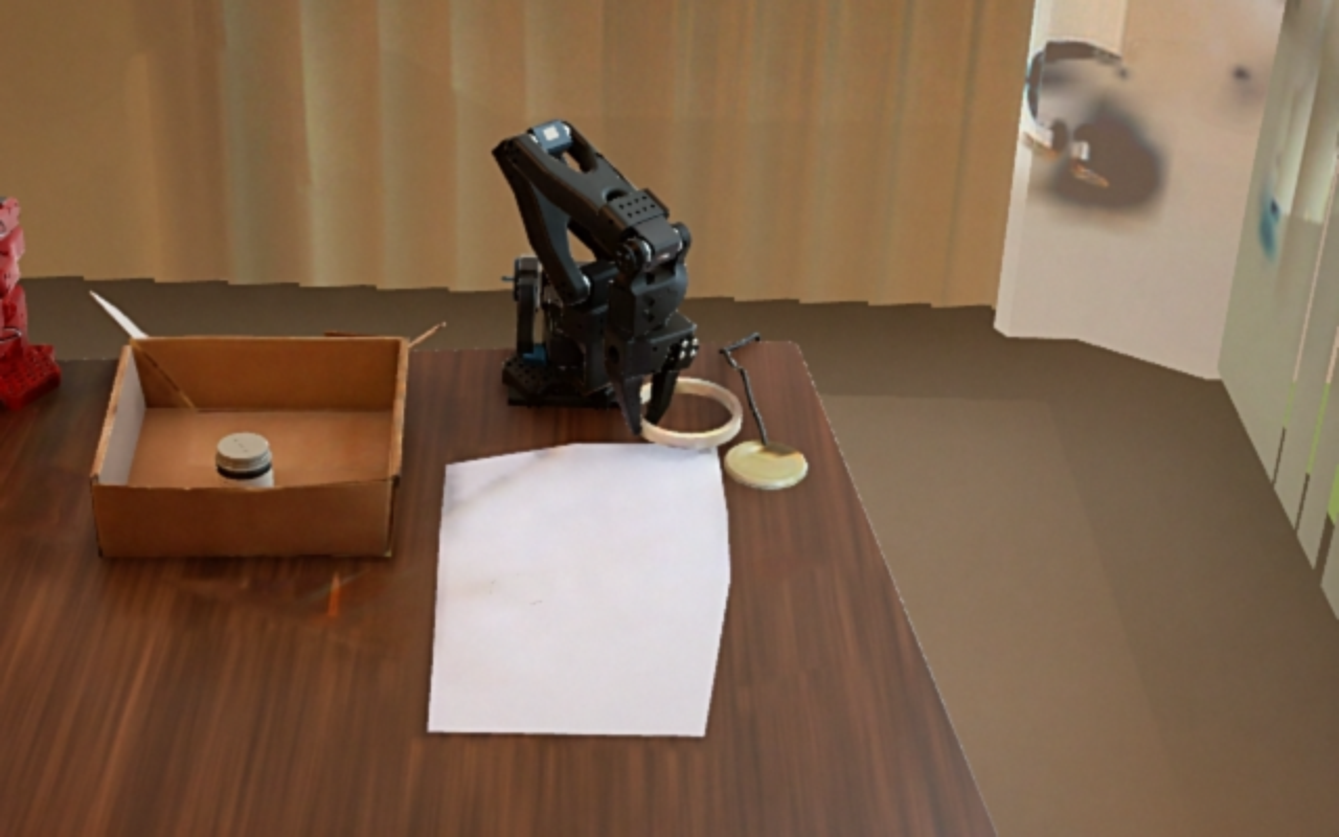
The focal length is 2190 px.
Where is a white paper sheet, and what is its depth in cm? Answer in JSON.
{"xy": [595, 563], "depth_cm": 161.5}
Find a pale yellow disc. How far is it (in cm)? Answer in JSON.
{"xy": [773, 463], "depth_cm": 174.1}
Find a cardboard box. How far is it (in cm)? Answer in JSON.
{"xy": [331, 471], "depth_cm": 170.6}
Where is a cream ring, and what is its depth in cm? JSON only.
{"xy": [712, 438], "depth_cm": 175.1}
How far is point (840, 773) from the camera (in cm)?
142.7
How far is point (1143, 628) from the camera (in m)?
2.872
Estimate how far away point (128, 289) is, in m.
3.549
